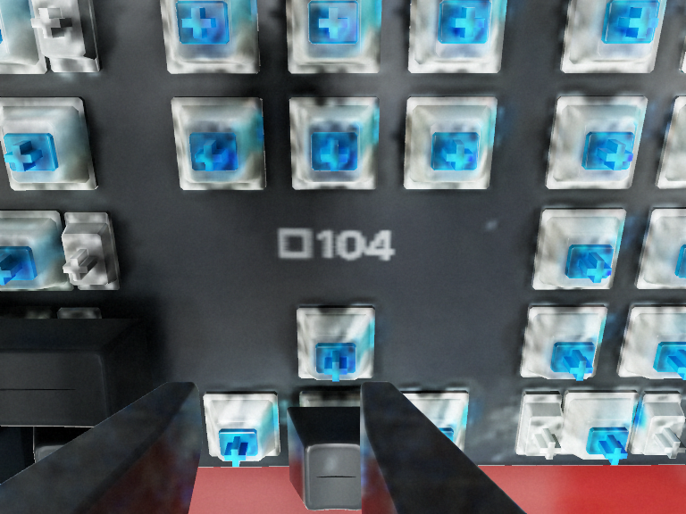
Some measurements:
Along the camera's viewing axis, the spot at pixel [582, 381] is 0.120 m out.
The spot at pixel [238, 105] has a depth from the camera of 0.098 m.
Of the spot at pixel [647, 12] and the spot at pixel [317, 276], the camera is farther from the spot at pixel [317, 276].
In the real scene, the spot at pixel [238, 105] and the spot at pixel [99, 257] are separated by 0.036 m, point to point.
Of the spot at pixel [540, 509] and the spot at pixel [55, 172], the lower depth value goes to the spot at pixel [55, 172].
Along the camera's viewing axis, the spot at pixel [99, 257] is 0.104 m out.
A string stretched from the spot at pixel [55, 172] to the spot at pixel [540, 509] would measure 0.131 m.
